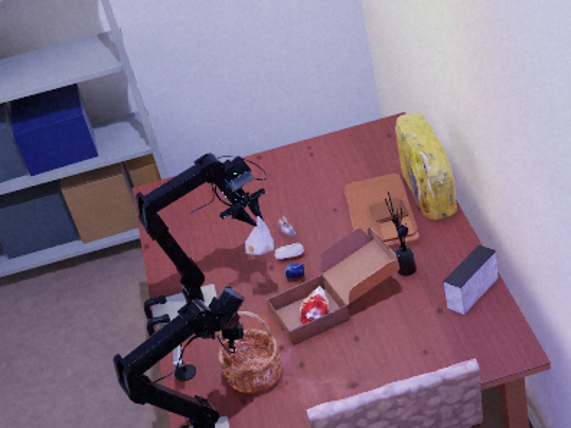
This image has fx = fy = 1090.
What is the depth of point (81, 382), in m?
4.50
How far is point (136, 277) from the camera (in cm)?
499.0
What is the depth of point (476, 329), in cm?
328.7
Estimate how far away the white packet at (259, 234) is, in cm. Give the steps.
Physical span ≈ 12.6 cm
Edges: (259, 216), (259, 255)
Apparent span = 255 − 216 = 39 px
Distance = focal length × physical span ÷ apparent span = 1090 × 12.6 ÷ 39 = 352.2 cm
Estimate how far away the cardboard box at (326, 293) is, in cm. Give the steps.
Physical span ≈ 43.0 cm
Edges: (282, 330), (386, 243)
Apparent span = √((386 − 282)² + (330 − 243)²) = 136 px
Distance = focal length × physical span ÷ apparent span = 1090 × 43.0 ÷ 136 = 344.6 cm
